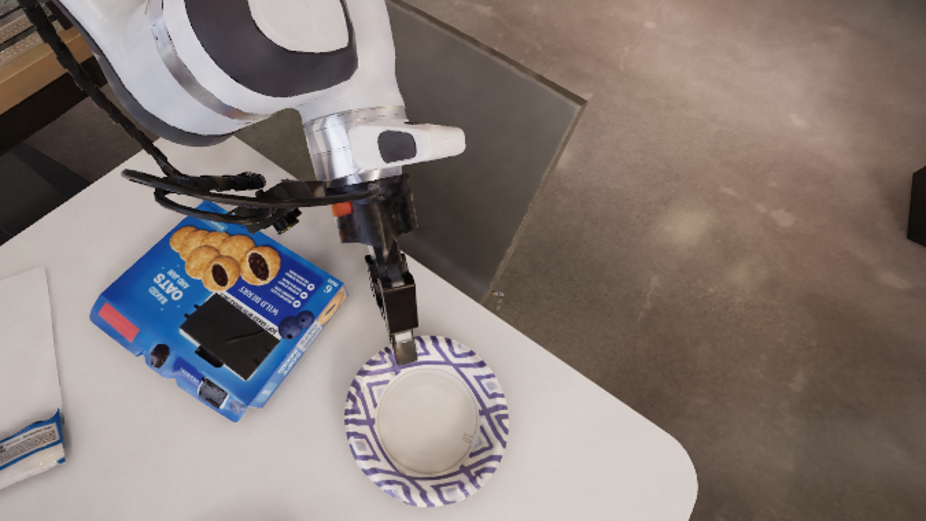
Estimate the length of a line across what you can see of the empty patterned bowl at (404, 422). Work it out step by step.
Real span ≈ 15.2 cm
Opposite edges: (367, 360), (488, 481)
Span in the image = √((488 − 367)² + (481 − 360)²) = 171 px
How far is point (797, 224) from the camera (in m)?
1.514
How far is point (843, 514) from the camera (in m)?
1.073
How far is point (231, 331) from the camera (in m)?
0.388
